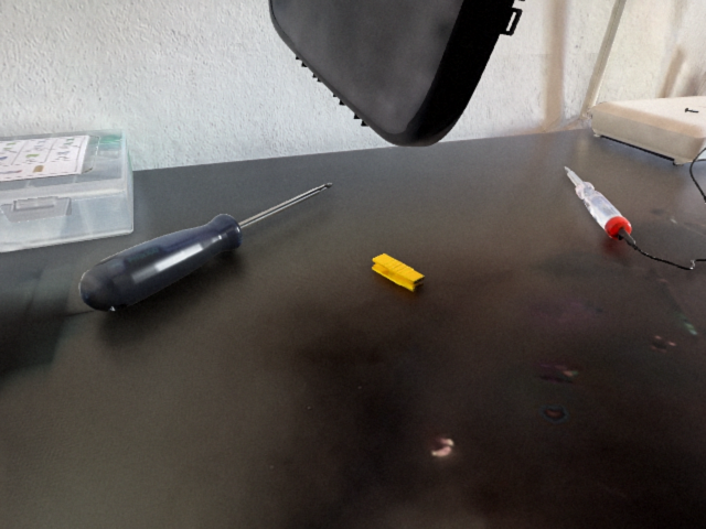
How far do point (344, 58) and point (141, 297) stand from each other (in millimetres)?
149

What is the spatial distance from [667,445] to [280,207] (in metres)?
0.232

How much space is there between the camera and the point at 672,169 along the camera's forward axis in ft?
1.372

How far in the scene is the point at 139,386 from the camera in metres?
0.176

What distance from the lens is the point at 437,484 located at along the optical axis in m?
0.144

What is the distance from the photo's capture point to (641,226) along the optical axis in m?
0.311

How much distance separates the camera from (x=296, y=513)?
135 millimetres

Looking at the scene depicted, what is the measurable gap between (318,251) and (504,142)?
30.4cm

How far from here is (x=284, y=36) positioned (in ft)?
0.861

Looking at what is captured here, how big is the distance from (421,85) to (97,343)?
0.174m

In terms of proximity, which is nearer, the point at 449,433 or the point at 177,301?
the point at 449,433

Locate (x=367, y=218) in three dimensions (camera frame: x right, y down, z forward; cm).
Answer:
(1.0, -3.2, 31.2)

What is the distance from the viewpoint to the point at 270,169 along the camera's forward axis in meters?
0.394

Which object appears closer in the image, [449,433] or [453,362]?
[449,433]

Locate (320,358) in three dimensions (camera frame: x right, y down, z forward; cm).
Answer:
(-1.4, 4.0, 19.2)

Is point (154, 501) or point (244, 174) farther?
point (244, 174)

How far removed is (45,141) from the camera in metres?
0.325
